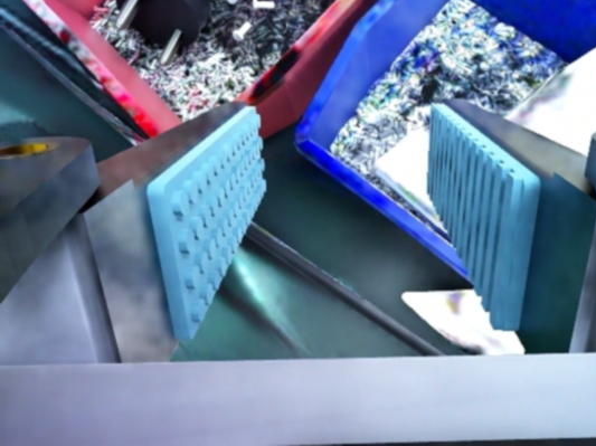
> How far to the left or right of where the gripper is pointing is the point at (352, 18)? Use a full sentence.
To be in line with the point at (352, 18), the fingertips should slide 0.003 metres right.
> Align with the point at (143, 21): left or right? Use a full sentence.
With the gripper as reference, the point at (143, 21) sits to the left.
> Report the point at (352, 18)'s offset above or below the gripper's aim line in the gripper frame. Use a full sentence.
The TCP, moving up or down in the gripper frame to center on the point at (352, 18), needs to go 0.031 metres up.
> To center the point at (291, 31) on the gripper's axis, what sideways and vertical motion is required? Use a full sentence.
The in-plane displacement from the gripper axis to the point at (291, 31) amounts to 0.024 metres left and 0.026 metres up.
